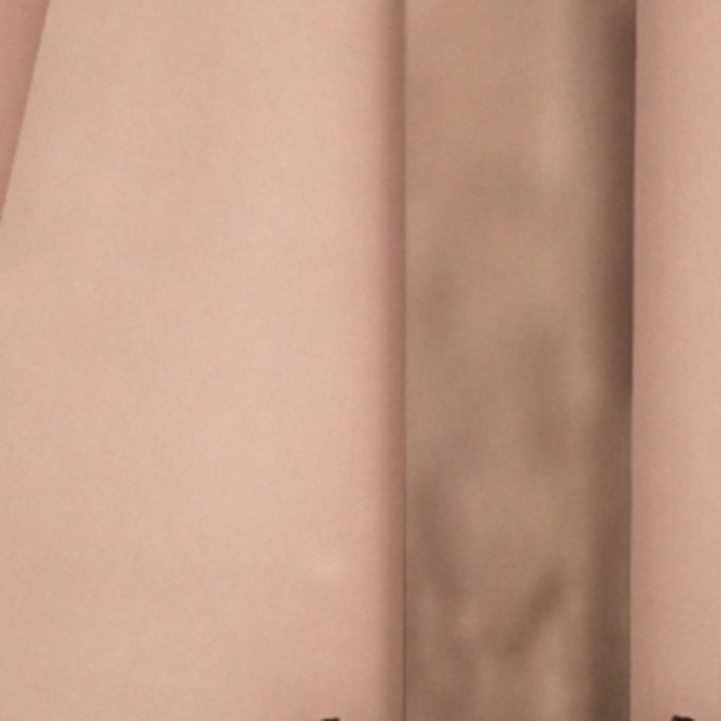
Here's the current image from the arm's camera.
What's the depth to the surface at (x=625, y=567)?
Options: 14.4 cm | 8.4 cm
14.4 cm
What's the depth to the surface at (x=670, y=174)?
Options: 5.6 cm | 14.9 cm | 9.1 cm | 24.4 cm
14.9 cm
What's the depth to the surface at (x=211, y=275)?
Options: 7.1 cm | 15.6 cm
15.6 cm
What's the depth to the surface at (x=118, y=520)?
Options: 8.4 cm | 15.9 cm
15.9 cm
What's the depth to the surface at (x=415, y=651)?
Options: 36.8 cm | 14.6 cm | 23.2 cm | 9.2 cm
14.6 cm
What's the depth to the surface at (x=258, y=172)?
Options: 15.5 cm | 32.3 cm
15.5 cm
